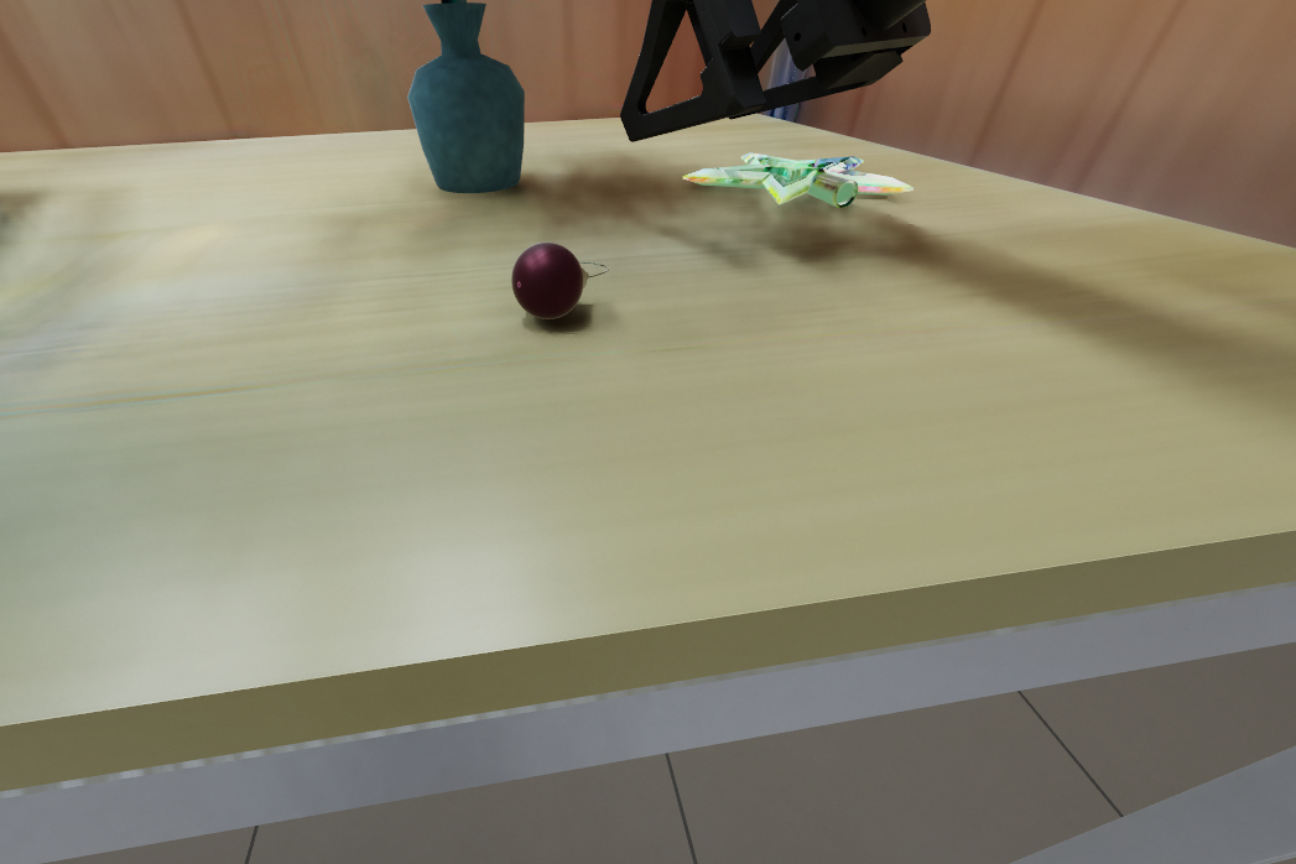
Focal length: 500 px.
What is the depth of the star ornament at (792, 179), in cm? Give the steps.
Actual size: about 14.1 cm
Edges: (683, 176), (905, 184)
Apparent size = sqrt((905 - 683)^2 + (184 - 176)^2) = 222 px
Distance = focal length * actual size / apparent size = 500 * 14.1 / 222 = 31.8 cm
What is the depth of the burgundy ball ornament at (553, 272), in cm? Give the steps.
Actual size: about 2.7 cm
Edges: (522, 307), (572, 253)
Apparent size = sqrt((572 - 522)^2 + (307 - 253)^2) = 74 px
Distance = focal length * actual size / apparent size = 500 * 2.7 / 74 = 18.2 cm
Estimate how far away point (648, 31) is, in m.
0.217
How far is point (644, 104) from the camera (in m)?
0.246
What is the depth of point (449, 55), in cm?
32.1
